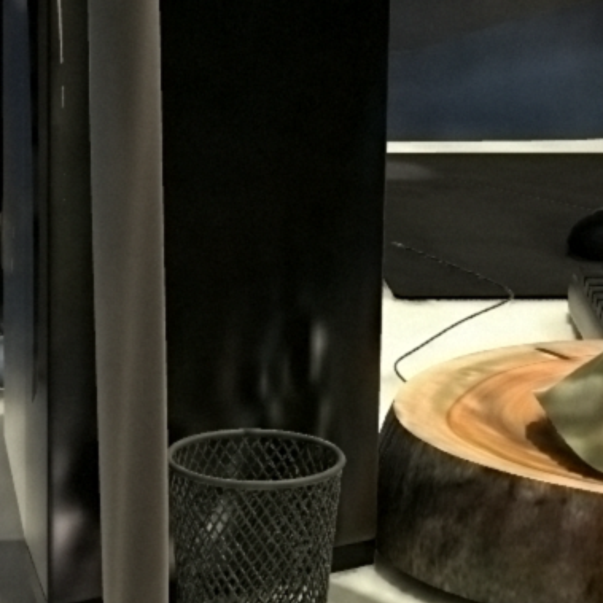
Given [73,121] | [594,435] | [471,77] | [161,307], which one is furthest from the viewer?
[471,77]

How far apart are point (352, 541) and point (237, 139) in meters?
0.24

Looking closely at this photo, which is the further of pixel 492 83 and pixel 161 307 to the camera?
pixel 492 83

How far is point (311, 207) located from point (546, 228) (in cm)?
82.6

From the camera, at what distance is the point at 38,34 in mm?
1603

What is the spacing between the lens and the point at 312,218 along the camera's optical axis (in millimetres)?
1682

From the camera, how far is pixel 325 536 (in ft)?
5.24

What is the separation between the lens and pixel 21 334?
1.73m

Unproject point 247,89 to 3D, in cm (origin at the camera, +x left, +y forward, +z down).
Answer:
(2.6, 164.0, -10.4)

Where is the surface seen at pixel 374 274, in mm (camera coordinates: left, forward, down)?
(-38, 1713, -14)

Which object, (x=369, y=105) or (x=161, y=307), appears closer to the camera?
(x=161, y=307)

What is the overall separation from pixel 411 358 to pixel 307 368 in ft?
1.48

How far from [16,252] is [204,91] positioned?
185 millimetres

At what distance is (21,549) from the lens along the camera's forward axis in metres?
1.77

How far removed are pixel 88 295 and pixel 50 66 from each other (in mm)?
115

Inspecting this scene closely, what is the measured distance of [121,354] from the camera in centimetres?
110.3

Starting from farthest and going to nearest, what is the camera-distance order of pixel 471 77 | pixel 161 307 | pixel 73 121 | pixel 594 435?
pixel 471 77
pixel 594 435
pixel 73 121
pixel 161 307

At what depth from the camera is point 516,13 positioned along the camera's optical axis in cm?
280.8

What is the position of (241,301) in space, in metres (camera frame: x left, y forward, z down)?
(0.030, 1.667, 0.000)

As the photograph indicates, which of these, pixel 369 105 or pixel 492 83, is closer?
pixel 369 105

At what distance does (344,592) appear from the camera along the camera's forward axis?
1.72 metres

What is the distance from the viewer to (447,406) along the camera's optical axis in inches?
70.76

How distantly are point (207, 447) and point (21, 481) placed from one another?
13.1 cm
